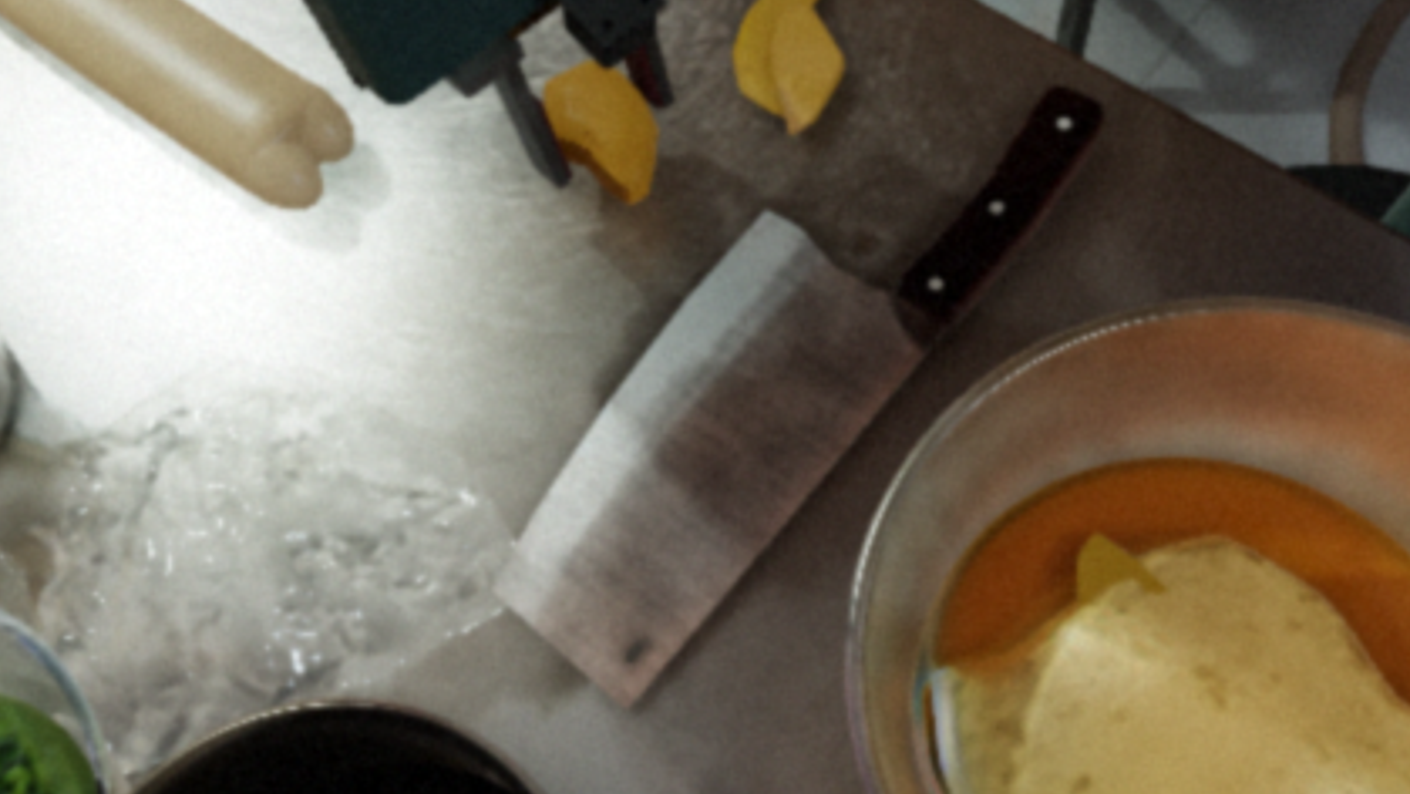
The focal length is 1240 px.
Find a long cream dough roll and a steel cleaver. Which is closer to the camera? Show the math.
Long cream dough roll: pixel (203, 58), depth ≈ 51.8 cm
Steel cleaver: pixel (738, 462), depth ≈ 46.1 cm
Depths: 46.1 < 51.8
Answer: steel cleaver
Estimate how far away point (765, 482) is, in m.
0.457
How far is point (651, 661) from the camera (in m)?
0.440
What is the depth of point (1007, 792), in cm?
36.9
